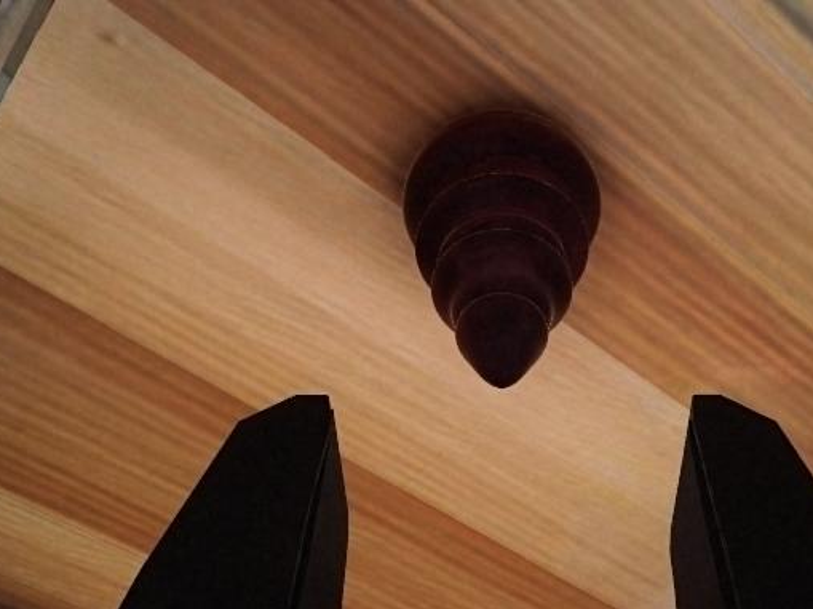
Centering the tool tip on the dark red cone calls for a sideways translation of 0.3cm left.
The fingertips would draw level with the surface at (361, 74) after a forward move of 6.2cm.
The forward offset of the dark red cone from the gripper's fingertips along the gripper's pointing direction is 2.3cm.
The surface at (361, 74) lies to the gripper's left.
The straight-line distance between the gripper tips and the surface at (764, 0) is 8.2cm.
